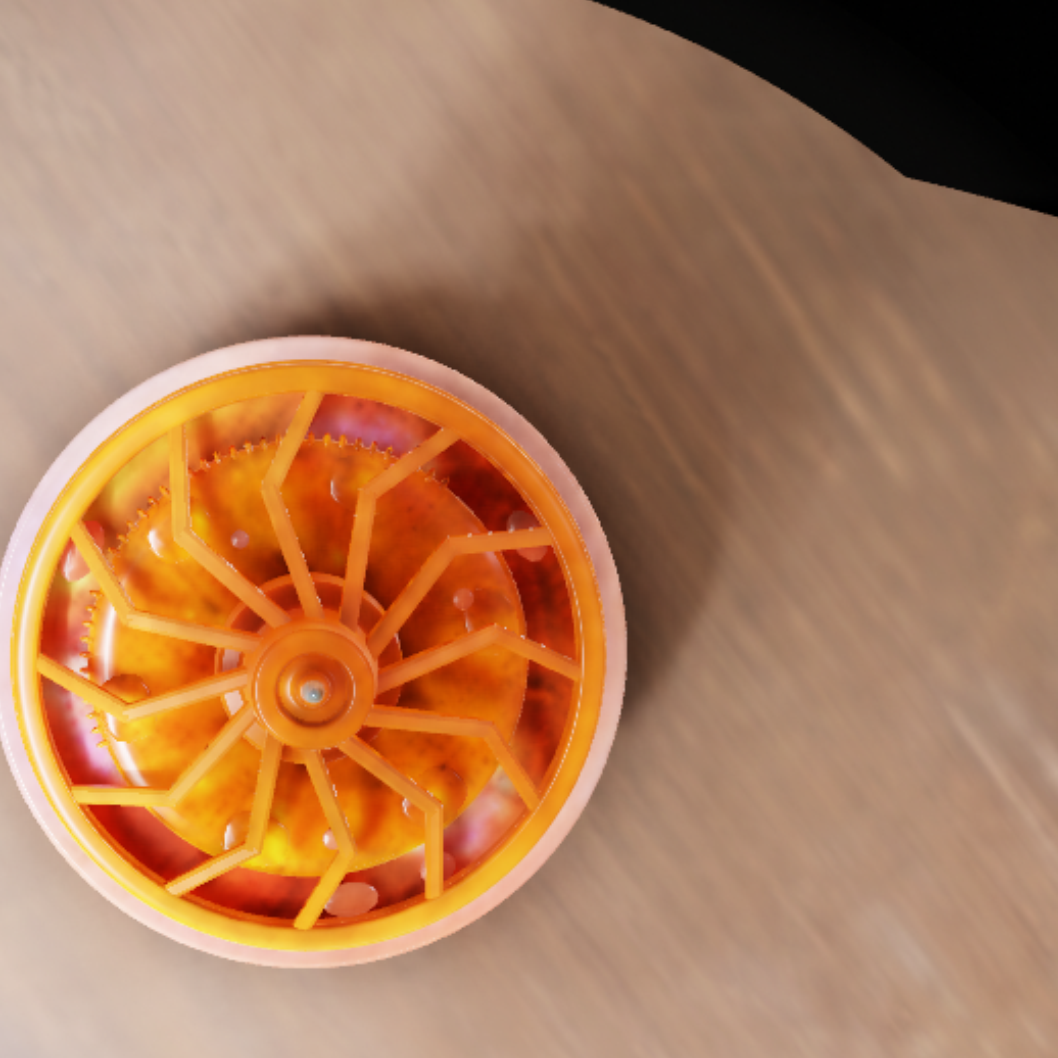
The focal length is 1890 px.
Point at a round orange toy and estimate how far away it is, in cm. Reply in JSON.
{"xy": [207, 648], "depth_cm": 15.2}
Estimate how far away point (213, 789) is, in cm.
15.4
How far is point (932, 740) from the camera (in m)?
0.18
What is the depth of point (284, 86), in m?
0.17
